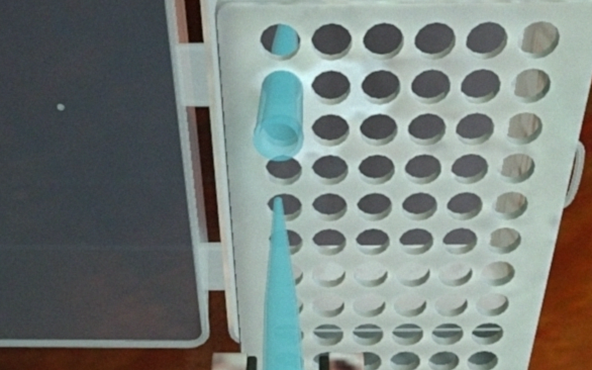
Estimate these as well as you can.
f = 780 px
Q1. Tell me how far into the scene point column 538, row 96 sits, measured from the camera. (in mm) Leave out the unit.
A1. 164

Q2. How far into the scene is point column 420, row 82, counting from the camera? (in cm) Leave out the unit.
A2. 22.4

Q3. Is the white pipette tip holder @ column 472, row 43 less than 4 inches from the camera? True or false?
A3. false

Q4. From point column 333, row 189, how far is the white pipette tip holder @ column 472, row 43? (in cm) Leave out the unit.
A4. 6.9

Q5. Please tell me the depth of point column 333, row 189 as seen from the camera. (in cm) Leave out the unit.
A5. 17.7

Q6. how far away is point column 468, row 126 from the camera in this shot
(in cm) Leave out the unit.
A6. 23.3

